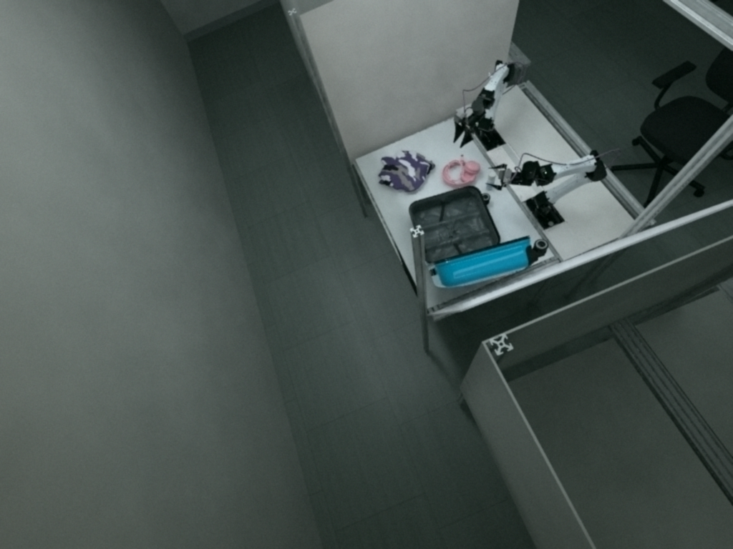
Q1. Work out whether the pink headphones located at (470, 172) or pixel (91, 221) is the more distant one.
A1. pink headphones located at (470, 172)

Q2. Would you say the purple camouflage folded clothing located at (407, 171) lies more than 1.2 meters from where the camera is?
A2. yep

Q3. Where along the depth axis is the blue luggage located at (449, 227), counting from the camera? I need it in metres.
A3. 2.02

